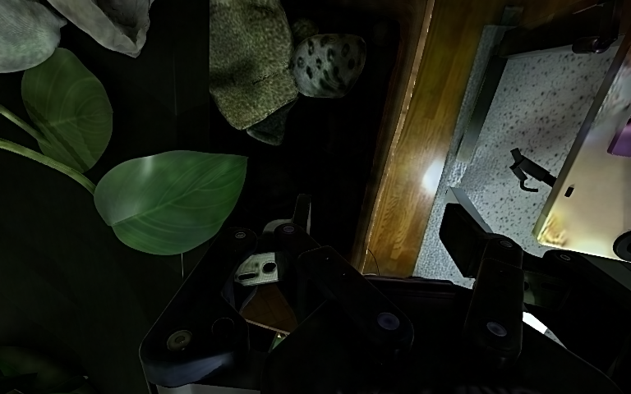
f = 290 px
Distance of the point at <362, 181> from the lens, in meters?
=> 0.353 m
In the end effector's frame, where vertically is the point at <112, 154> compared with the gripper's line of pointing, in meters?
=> 0.020 m up
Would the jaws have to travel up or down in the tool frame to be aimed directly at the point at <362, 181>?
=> down
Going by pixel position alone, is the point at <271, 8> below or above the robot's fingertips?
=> above
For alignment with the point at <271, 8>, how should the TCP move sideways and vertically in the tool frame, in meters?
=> 0.078 m left / 0.120 m up
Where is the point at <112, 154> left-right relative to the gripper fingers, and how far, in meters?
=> 0.175 m left
